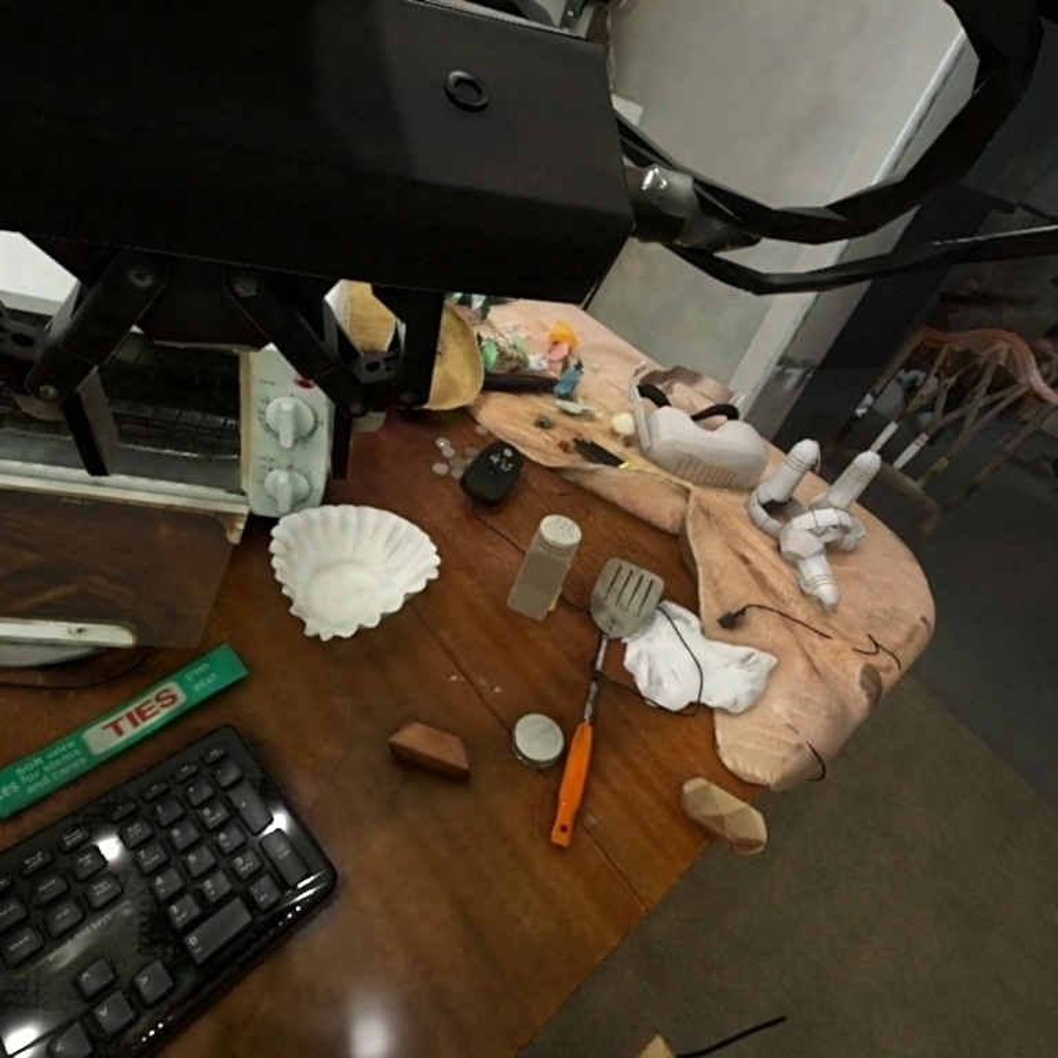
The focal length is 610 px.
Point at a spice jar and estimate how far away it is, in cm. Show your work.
Location: (562, 535)
Endpoints: (524, 558), (566, 574)
Apparent span = sqrt((566 - 524)^2 + (574 - 558)^2) = 45 px
True span ≈ 4.2 cm
Distance from the camera = focal length * true span / apparent span = 610 * 4.2 / 45 = 56.9 cm
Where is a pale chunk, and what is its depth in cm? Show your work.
Location: (715, 814)
Endpoints: (709, 834), (736, 799)
Apparent span = sqrt((736 - 709)^2 + (834 - 799)^2) = 44 px
True span ≈ 3.6 cm
Distance from the camera = focal length * true span / apparent span = 610 * 3.6 / 44 = 49.9 cm
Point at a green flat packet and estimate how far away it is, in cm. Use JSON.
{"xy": [141, 710], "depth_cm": 43.9}
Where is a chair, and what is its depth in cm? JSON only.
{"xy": [993, 343], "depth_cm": 159.0}
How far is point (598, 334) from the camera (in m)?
1.241
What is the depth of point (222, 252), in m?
0.088
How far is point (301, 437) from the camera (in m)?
0.538
